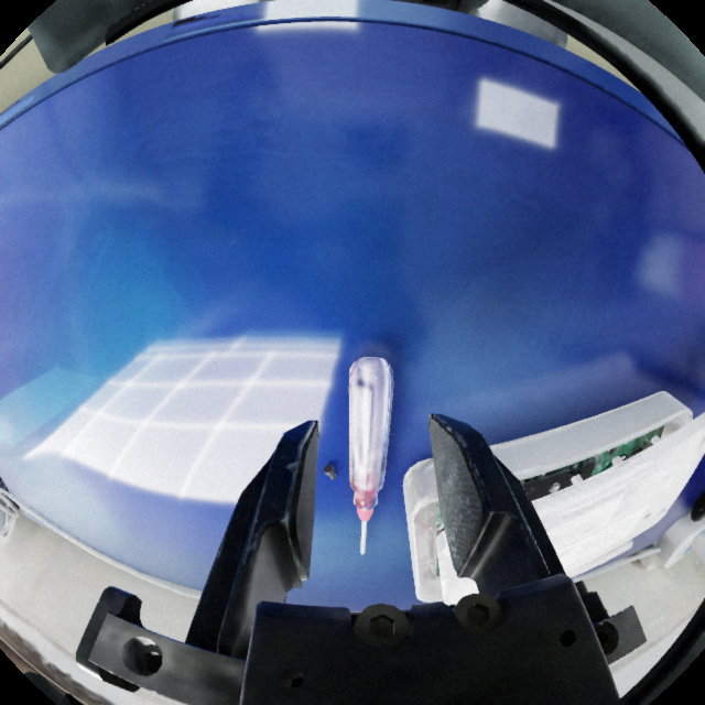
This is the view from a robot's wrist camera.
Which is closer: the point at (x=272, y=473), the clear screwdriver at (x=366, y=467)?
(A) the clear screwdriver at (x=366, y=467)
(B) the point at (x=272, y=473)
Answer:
B
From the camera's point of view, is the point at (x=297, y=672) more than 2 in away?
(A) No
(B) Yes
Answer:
A
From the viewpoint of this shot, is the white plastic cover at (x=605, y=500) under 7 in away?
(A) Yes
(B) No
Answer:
A
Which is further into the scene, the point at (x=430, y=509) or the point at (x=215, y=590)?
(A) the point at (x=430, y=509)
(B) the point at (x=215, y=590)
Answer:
A
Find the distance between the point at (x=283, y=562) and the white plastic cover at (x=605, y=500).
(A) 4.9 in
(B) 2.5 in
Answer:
A
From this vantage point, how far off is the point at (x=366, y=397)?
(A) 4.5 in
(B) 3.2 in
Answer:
A
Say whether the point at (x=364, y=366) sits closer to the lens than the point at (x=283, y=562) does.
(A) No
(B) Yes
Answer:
A
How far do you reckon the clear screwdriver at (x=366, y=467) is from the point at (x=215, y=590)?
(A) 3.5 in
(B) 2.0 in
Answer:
A
